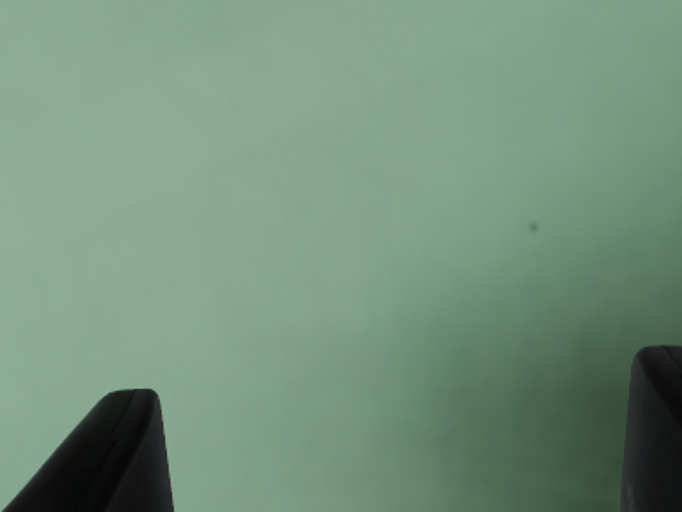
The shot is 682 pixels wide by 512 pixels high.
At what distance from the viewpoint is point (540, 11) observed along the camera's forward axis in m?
0.321

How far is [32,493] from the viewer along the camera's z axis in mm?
100

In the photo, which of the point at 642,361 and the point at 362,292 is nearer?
the point at 642,361

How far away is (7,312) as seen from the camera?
31.2 cm

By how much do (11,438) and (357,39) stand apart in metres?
0.128

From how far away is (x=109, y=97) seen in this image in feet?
1.023

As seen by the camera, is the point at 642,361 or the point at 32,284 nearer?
the point at 642,361

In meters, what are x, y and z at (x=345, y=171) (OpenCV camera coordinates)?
(0.001, -0.021, 0.319)

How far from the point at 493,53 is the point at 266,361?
0.095 metres

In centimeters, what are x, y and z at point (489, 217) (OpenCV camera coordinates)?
(3.7, -1.0, 32.3)

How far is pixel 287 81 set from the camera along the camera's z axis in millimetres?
316

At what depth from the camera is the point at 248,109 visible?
31.5 cm

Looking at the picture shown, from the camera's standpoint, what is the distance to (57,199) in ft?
1.023

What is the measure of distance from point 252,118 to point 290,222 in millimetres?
27

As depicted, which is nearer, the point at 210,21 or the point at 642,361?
the point at 642,361

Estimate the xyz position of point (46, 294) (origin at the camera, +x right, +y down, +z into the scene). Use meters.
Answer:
(-0.071, 0.009, 0.313)

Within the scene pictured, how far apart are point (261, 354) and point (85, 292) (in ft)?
0.148

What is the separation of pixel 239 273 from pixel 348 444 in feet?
0.166

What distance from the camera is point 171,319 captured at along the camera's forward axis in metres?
0.316

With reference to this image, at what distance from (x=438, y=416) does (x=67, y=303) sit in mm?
95

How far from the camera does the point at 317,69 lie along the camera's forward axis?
1.039 feet
